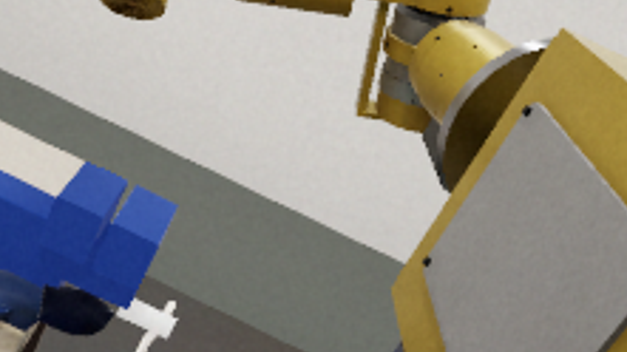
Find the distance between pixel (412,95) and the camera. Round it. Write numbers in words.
ninety-one centimetres
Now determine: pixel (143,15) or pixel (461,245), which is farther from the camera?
pixel (143,15)
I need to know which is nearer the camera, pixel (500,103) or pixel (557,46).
pixel (557,46)
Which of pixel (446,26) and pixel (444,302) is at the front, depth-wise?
pixel (444,302)
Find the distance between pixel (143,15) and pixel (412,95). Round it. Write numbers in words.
thirty-one centimetres
